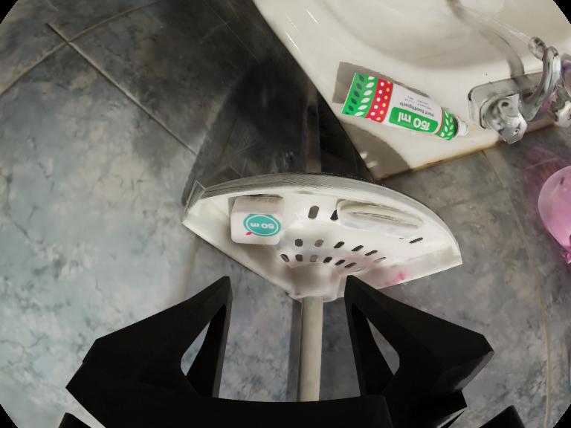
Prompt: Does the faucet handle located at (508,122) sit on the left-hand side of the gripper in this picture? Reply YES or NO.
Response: NO

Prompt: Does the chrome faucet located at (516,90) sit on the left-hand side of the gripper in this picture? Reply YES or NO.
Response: NO

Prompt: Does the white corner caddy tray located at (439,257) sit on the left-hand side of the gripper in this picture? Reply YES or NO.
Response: NO

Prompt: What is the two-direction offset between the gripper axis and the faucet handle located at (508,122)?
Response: right: 23.5 cm; up: 10.6 cm

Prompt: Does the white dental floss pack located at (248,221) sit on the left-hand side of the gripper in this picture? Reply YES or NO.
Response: YES

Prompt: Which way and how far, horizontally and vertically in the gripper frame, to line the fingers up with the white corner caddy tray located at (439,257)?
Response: right: 16.8 cm; down: 5.1 cm

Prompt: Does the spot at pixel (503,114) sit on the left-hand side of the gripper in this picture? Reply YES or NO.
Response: NO

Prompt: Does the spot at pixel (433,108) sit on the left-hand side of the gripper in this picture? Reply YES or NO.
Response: NO

